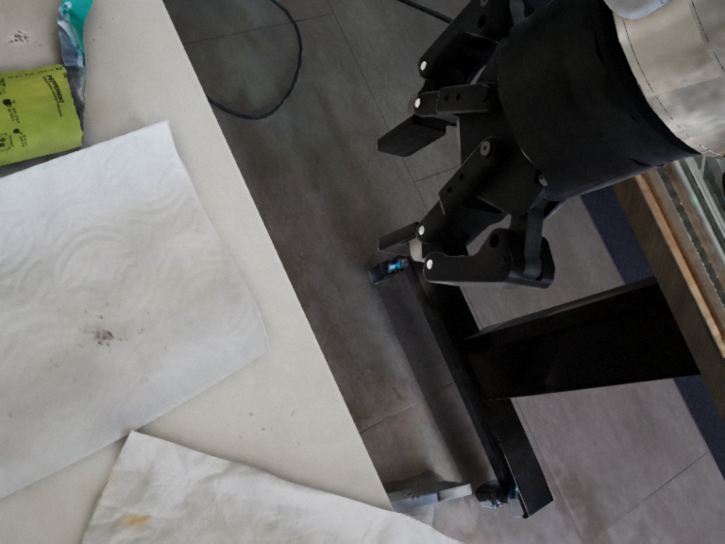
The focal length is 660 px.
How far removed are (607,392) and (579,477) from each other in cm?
22.7

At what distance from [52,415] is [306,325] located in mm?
172

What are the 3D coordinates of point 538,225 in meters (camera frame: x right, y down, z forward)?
(0.073, -0.019, 0.274)

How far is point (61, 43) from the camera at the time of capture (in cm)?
45.0

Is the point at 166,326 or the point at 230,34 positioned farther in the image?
the point at 230,34

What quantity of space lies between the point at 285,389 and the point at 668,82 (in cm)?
33.1

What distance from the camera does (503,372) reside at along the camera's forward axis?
1239 mm

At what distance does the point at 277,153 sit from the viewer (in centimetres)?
146.2

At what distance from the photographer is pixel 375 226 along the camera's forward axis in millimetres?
1507

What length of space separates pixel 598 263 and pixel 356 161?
2.295ft

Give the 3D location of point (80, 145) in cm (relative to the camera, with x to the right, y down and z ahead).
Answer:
(-19.0, -8.5, 44.5)

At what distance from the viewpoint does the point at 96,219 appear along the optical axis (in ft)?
1.426

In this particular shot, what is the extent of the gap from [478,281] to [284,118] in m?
1.281

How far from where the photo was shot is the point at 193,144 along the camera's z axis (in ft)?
1.566

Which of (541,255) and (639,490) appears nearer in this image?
(541,255)

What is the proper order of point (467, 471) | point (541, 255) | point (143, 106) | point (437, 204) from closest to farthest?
1. point (541, 255)
2. point (437, 204)
3. point (143, 106)
4. point (467, 471)

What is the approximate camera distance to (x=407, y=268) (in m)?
1.356

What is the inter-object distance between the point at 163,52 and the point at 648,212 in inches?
23.64

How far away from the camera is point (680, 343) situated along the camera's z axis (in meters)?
0.865

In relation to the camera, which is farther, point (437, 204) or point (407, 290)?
point (407, 290)

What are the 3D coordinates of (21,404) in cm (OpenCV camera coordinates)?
(-20.4, 7.9, 39.3)

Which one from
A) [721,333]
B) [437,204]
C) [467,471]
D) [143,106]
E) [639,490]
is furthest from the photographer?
[639,490]

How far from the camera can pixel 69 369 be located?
1.338ft
